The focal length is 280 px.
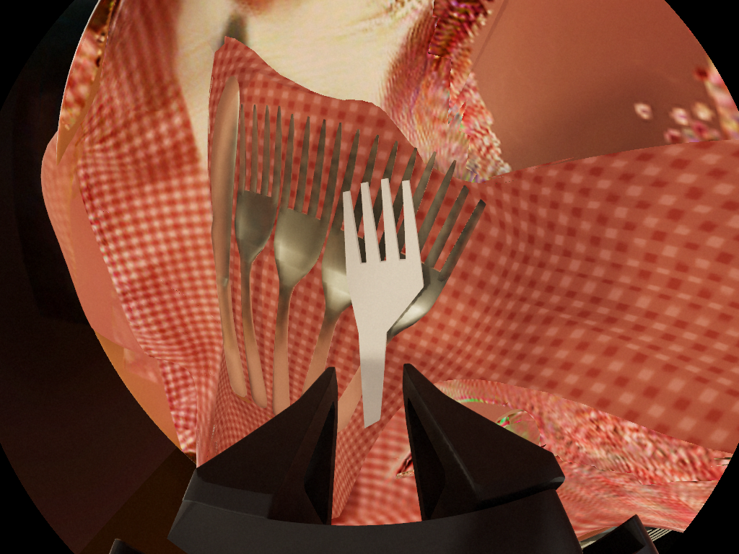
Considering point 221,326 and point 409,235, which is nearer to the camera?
point 409,235

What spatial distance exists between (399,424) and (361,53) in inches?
5.87

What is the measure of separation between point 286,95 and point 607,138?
0.350 ft

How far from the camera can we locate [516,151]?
0.178 feet

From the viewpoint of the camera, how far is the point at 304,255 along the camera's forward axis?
11.3 cm

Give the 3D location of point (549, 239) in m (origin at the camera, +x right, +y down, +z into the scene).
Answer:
(0.050, -0.010, 0.066)

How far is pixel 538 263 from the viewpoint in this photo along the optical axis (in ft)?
0.240

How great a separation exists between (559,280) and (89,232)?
0.213 metres

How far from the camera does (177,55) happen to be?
0.063 meters

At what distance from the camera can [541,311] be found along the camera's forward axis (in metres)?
0.071

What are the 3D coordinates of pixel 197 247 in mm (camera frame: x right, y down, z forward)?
(-94, -16, 132)

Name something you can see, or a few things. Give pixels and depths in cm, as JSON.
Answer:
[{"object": "steel knife", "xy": [222, 249], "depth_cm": 12.9}, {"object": "steel fork", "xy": [423, 304], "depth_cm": 10.4}, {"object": "white fork", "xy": [394, 288], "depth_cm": 9.4}]

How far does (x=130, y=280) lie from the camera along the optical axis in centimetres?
12.3

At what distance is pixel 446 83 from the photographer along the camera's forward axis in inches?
2.40

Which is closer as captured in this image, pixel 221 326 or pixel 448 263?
pixel 448 263

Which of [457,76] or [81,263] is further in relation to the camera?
[81,263]

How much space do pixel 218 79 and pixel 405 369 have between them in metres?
0.142

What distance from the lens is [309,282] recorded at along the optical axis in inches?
4.84
